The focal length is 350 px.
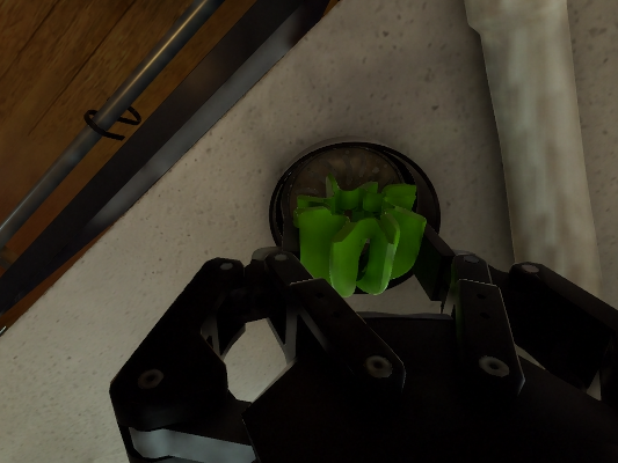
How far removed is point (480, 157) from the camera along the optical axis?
20.8 centimetres

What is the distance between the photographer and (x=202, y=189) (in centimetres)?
20.8

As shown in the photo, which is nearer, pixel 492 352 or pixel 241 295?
pixel 492 352

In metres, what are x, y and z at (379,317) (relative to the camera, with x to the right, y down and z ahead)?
(0.020, 0.024, 0.099)

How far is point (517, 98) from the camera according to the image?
0.543 ft

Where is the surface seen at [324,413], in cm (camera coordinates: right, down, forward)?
(0.3, 3.7, 7.1)

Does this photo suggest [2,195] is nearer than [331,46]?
No

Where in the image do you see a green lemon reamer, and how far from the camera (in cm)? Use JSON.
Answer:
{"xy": [404, 234], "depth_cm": 15.6}

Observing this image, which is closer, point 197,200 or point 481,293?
point 481,293

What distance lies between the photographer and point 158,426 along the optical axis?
0.072 meters

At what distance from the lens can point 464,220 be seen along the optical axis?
0.736 ft

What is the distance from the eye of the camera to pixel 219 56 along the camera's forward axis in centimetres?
21.4

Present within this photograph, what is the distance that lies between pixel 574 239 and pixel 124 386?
0.213 metres

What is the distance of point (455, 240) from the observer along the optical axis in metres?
0.230

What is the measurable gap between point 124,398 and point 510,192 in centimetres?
20.2

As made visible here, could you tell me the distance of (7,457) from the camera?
0.991ft

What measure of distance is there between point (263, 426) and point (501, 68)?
17.8cm

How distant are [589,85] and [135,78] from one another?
0.283 meters
